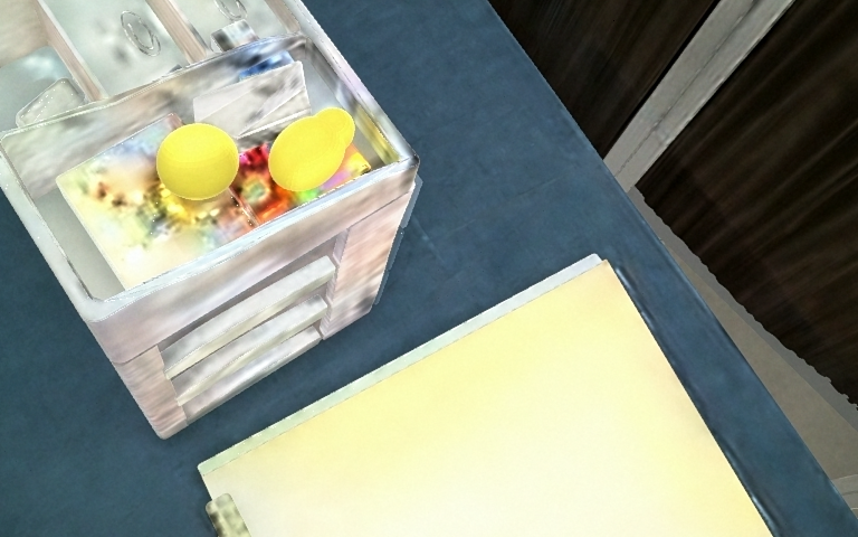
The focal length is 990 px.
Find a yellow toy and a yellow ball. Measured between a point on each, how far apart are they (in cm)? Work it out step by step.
Yellow toy: pixel (323, 150), depth ~ 40.3 cm
Yellow ball: pixel (189, 156), depth ~ 39.2 cm
Difference across the image ~ 5.2 cm
Depth difference = 40.3 - 39.2 = 1.1 cm
Straight-line distance = sqrt(difference across the image**2 + depth difference**2) = sqrt(5.2**2 + 1.1**2) = 5.3 cm
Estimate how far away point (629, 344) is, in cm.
63.1
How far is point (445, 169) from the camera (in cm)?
65.9
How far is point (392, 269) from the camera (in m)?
0.632
